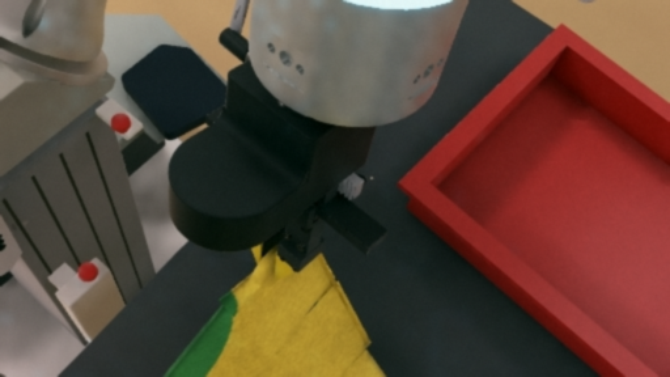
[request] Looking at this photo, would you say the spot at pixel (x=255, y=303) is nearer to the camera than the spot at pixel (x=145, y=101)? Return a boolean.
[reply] True
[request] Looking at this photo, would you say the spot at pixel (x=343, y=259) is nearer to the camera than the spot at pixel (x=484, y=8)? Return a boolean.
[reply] True
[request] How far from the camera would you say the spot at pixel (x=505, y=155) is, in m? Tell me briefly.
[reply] The depth is 0.810 m.
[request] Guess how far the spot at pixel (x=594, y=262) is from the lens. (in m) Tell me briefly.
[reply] It's 0.765 m away.
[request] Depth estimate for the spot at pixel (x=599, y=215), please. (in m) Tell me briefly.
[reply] 0.791 m, roughly.
